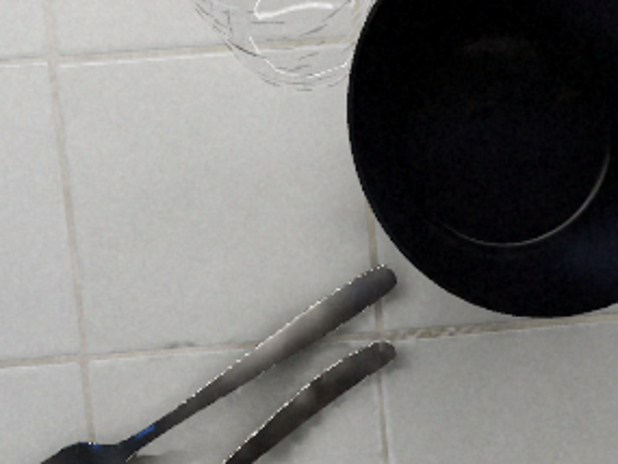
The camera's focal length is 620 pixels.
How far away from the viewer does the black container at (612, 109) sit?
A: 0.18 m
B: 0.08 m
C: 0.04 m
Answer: A: 0.18 m
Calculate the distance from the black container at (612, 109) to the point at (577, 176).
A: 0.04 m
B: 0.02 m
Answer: B: 0.02 m
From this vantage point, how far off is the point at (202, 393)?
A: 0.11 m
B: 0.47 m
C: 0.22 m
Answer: C: 0.22 m
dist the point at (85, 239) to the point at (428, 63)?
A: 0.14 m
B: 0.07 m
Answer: A: 0.14 m
